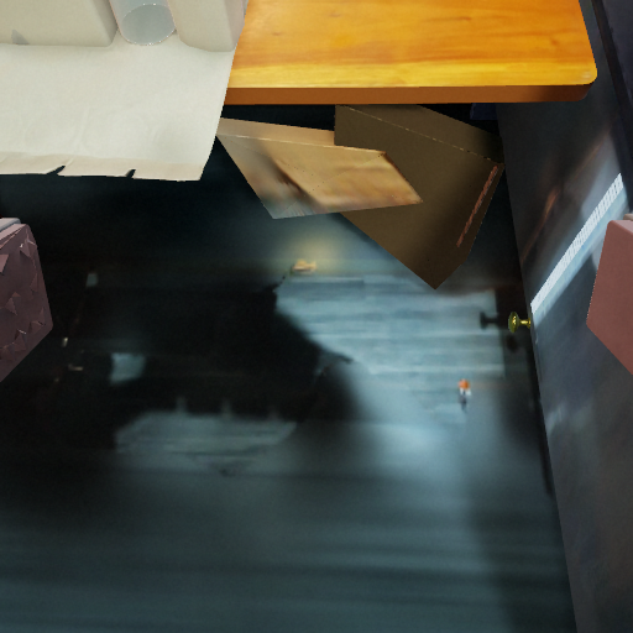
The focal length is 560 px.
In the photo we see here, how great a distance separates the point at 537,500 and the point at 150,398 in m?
0.54

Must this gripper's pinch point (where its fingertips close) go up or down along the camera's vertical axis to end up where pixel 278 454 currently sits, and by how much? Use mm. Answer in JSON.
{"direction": "down", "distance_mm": 195}

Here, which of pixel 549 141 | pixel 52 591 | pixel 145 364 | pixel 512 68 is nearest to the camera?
pixel 512 68

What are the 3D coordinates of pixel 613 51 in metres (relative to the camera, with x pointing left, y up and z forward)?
(-0.250, 0.223, 0.475)

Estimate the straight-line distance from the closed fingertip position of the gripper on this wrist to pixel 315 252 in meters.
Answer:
0.79

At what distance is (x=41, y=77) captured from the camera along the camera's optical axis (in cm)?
46.1

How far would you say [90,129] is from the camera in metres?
0.43

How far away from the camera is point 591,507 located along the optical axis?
57.0 centimetres

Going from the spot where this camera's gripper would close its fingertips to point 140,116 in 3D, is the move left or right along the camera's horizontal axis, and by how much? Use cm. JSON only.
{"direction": "left", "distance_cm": 13.8}

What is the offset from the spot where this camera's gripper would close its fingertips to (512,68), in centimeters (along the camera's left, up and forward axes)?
(-15.5, 19.0, 35.1)

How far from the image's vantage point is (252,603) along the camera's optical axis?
2.293 ft

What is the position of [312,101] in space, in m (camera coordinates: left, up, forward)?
(0.004, 0.176, 0.462)

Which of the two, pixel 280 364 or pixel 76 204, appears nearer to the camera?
pixel 280 364

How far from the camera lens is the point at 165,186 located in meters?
0.94

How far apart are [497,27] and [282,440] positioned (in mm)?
549

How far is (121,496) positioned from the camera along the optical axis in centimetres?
75.5

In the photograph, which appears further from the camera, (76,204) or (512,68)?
(76,204)

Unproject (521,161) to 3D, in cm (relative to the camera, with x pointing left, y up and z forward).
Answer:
(-28.1, 21.3, 77.5)

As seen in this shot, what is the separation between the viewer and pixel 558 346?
0.65 meters

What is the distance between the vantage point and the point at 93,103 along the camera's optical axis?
0.45m

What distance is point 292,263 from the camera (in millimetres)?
879

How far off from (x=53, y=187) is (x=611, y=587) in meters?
0.96

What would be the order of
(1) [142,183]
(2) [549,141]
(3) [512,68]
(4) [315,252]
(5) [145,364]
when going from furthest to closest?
1. (1) [142,183]
2. (4) [315,252]
3. (5) [145,364]
4. (2) [549,141]
5. (3) [512,68]

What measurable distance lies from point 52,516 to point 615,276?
0.82 metres

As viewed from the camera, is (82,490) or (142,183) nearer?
(82,490)

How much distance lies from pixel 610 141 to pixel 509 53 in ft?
0.42

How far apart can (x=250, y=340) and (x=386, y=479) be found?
0.903 ft
